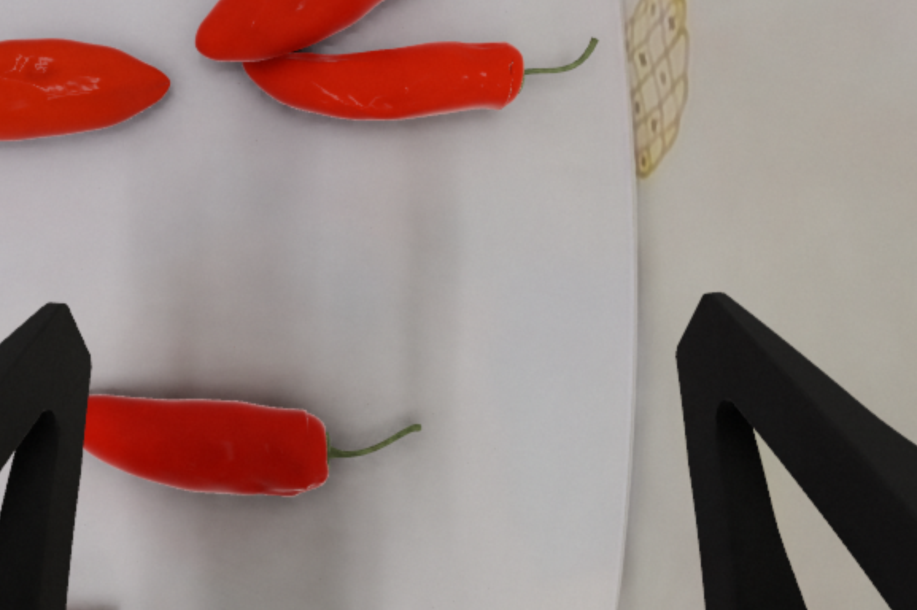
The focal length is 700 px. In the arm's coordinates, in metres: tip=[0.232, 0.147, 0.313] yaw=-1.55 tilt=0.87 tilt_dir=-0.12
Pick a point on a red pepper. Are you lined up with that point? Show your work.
Red pepper: pixel (53, 75)
Going straight down, the gripper lands at: (285, 317)
Offset right in the picture ≈ -0.106 m
Offset up in the picture ≈ 0.101 m
Picture right, in the arm's axes = (cos(yaw), sin(yaw)) = (cos(-1.55), sin(-1.55)) = (0.021, -1.000)
Picture up, in the arm's axes = (-sin(yaw), cos(yaw)) = (1.000, 0.021)
Move = offset right × picture right + offset up × picture up = -0.106 × (0.021, -1.000) + 0.101 × (1.000, 0.021) = (0.099, 0.108) m
Goal = tip + move = (0.232, 0.147) + (0.099, 0.108) = (0.331, 0.255) m
Length of the move = √(0.099² + 0.108²) = 0.147 m
Lined up (within 0.02 m)? 0.147 ≥ 0.02, so no
